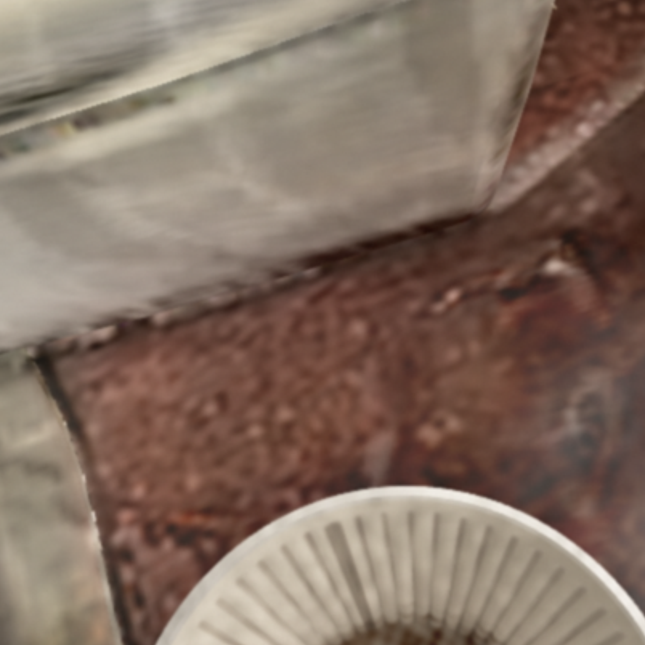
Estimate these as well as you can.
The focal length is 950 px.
[request] Distance of the spot at 316,602 from the lens (cm)? Digits only.
[reply] 12.8
[request] Find which of the spot at 324,214 and the spot at 520,612 lies farther from the camera.
[reply] spot at 324,214
[request] Roughly how much farther back than the spot at 299,626 is the spot at 31,555 (cm)? Digits only.
[reply] 2.9
[request] distance from camera to the spot at 21,158 (cm)? Digits only.
[reply] 11.7
[request] From where this photo was taken, how far away is the spot at 259,557 (cm)? Digits only.
[reply] 11.2
